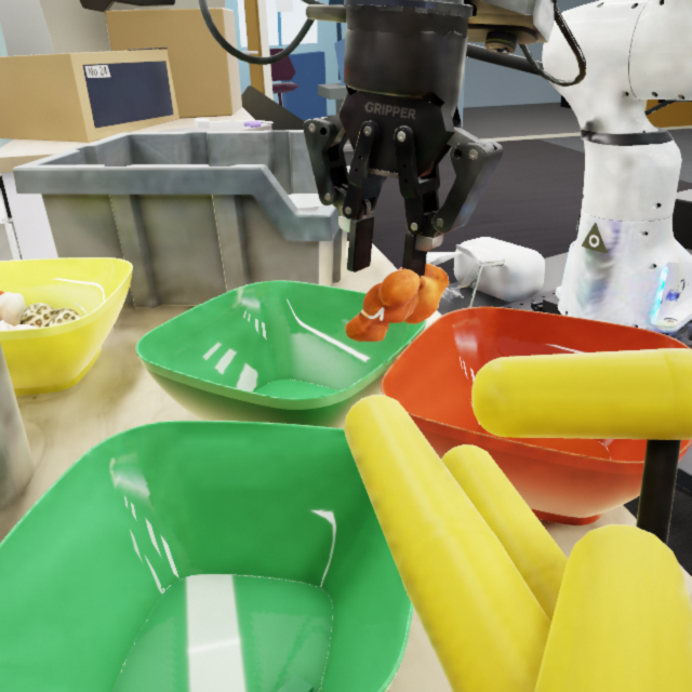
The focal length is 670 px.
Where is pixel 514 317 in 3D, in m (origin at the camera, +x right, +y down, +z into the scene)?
(0.140, -0.024, 0.557)

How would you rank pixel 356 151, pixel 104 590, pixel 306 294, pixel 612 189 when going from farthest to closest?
pixel 612 189, pixel 306 294, pixel 356 151, pixel 104 590

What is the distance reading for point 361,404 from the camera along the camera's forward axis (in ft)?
0.582

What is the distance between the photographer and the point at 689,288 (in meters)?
0.921

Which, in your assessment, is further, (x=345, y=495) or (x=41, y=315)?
(x=41, y=315)

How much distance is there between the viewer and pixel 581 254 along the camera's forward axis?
0.883m

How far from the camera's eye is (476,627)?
0.345 ft

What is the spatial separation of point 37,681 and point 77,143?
6.743 feet

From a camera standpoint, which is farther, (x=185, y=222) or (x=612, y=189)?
(x=612, y=189)

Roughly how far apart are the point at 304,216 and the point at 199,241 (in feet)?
0.447

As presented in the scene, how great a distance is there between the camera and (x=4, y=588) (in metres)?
0.310

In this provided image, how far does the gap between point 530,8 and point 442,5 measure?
0.266 ft

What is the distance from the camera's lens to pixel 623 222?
0.825 meters

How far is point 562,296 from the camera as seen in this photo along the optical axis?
36.83 inches

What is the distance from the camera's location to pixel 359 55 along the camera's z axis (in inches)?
15.51

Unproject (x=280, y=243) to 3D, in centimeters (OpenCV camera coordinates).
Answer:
(-7.4, -11.5, 75.0)

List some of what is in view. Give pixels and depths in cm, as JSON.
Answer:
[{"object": "orange-brown plush animal", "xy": [382, 300], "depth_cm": 44.0}, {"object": "white rounded box", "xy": [510, 283], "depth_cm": 105.9}]

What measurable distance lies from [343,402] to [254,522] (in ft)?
0.319
